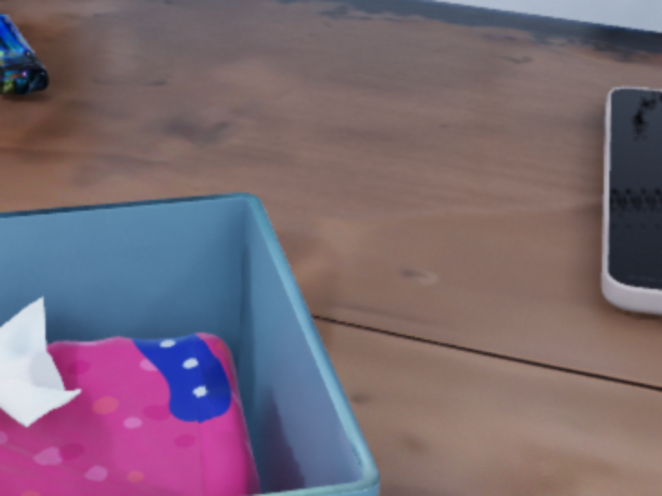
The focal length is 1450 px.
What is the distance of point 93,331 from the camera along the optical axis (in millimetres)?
376

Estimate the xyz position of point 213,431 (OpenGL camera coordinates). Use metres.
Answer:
(-0.025, -0.040, -0.315)

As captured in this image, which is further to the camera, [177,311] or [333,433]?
[177,311]

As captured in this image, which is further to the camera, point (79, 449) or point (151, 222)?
point (151, 222)

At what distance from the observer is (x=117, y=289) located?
372 millimetres

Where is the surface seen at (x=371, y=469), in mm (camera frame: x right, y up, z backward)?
(8, -42, -277)

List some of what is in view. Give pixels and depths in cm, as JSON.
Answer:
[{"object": "blue lighter", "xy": [13, 73], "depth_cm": 60.4}]

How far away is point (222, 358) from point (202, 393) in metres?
0.017

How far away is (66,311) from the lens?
37.1cm

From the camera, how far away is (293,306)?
1.067 feet

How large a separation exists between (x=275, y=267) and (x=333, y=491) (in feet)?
0.266

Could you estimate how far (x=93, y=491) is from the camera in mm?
296

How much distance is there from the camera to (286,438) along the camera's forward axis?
1.113 ft

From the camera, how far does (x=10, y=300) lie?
0.366 meters

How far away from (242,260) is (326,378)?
0.081 m

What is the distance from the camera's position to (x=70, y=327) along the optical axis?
37.4cm

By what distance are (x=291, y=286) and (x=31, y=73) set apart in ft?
1.009

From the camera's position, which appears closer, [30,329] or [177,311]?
[30,329]
